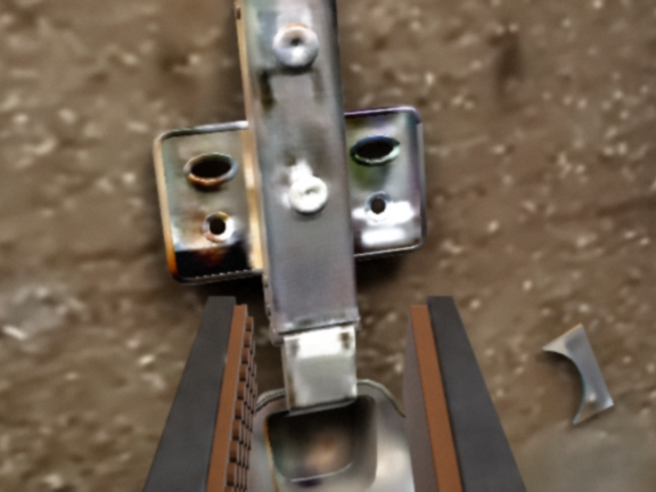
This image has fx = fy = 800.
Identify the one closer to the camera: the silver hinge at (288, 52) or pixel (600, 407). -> The silver hinge at (288, 52)
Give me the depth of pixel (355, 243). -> Approximately 164 mm
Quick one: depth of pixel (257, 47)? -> Approximately 141 mm
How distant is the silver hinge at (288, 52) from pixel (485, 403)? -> Approximately 69 mm
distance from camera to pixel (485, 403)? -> Approximately 112 mm
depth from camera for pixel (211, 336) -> Approximately 125 mm
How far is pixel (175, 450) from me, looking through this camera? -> Approximately 105 mm
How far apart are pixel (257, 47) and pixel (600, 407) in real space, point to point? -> Approximately 122 mm
